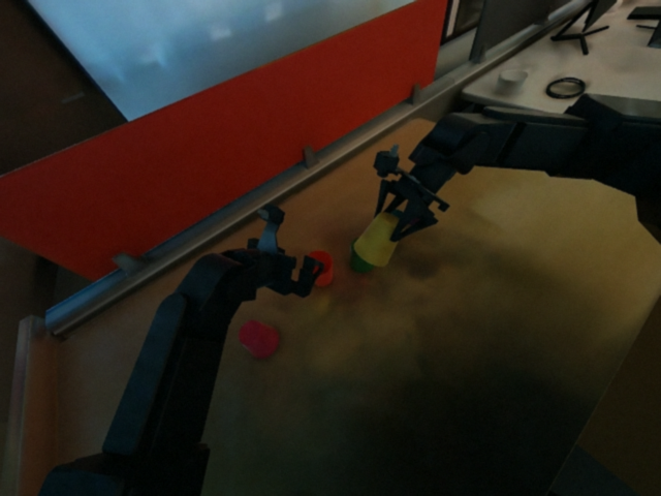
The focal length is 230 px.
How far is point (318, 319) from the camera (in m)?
0.58
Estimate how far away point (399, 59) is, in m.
0.88
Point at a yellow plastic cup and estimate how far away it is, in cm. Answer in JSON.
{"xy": [378, 253], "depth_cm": 41.9}
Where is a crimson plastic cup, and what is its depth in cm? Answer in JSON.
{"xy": [262, 344], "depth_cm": 50.6}
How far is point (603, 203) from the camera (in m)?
0.66
